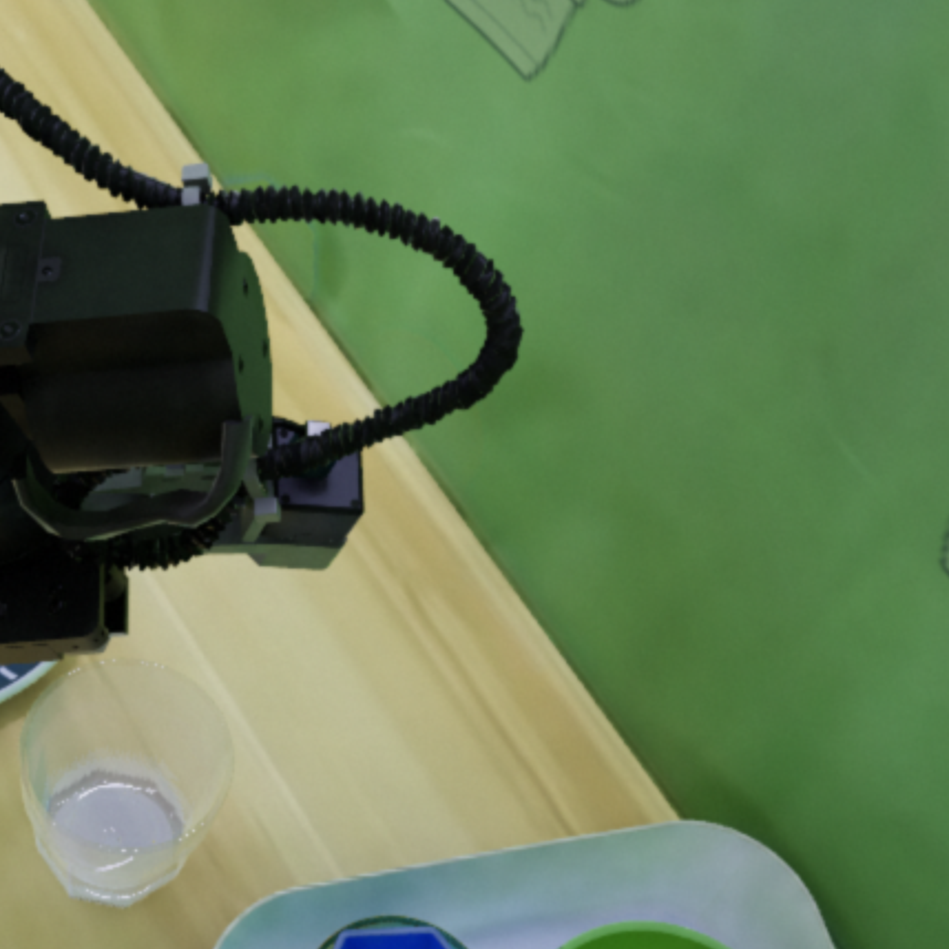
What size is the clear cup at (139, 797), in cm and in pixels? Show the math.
Actual size ~ 8.9 cm
Endpoints: (59, 677), (183, 862)
Apparent size = sqrt((183 - 59)**2 + (862 - 677)**2) = 223 px
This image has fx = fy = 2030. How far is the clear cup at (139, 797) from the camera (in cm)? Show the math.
Distance = focal length * actual size / apparent size = 2030 * 8.9 / 223 = 81.0 cm
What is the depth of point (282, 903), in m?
0.795
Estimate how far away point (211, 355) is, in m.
0.526
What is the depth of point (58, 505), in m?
0.585
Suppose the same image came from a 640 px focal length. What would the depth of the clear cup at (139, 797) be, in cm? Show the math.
Distance = focal length * actual size / apparent size = 640 * 8.9 / 223 = 25.5 cm
